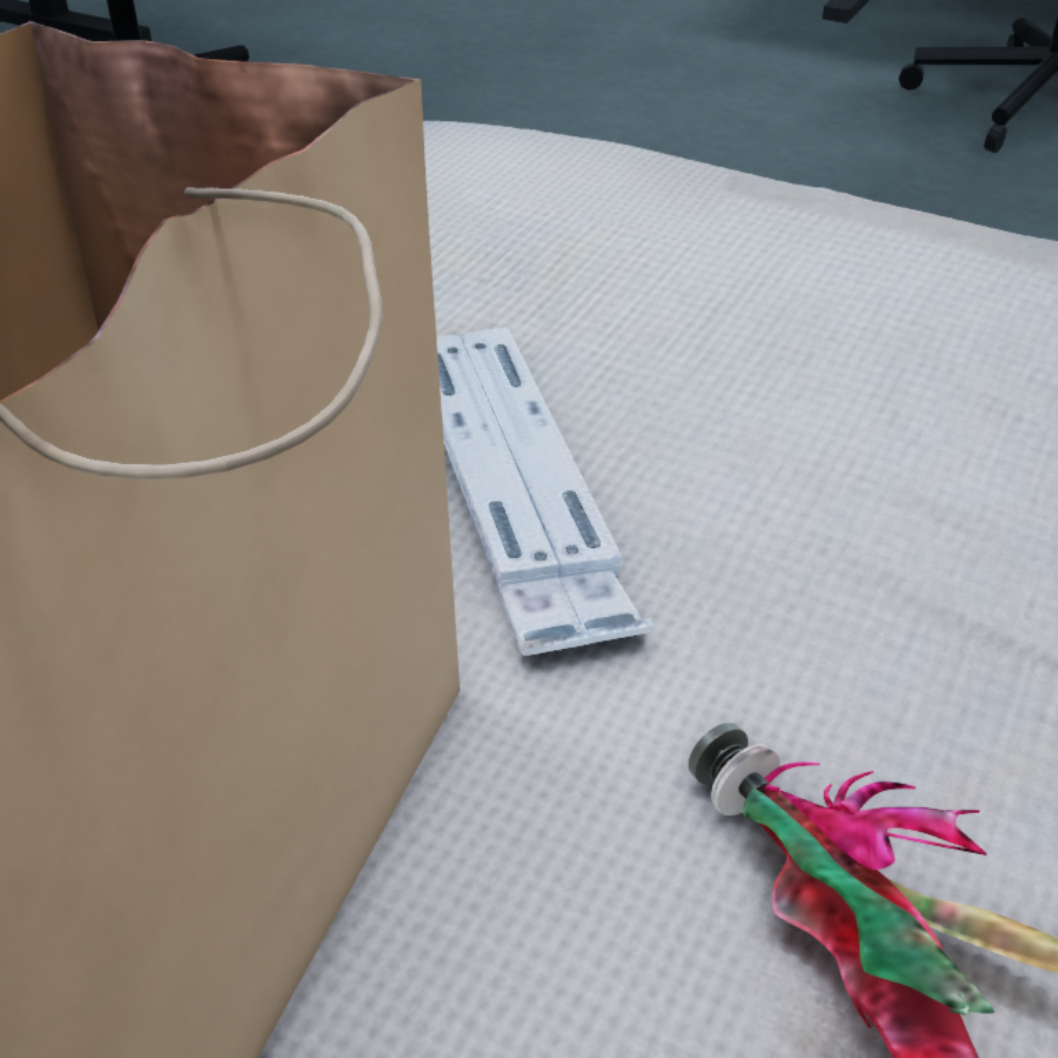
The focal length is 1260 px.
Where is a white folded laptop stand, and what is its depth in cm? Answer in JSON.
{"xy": [495, 463], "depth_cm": 67.3}
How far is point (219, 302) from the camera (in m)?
0.34
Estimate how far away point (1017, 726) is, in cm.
55.3
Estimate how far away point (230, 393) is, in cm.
34.6
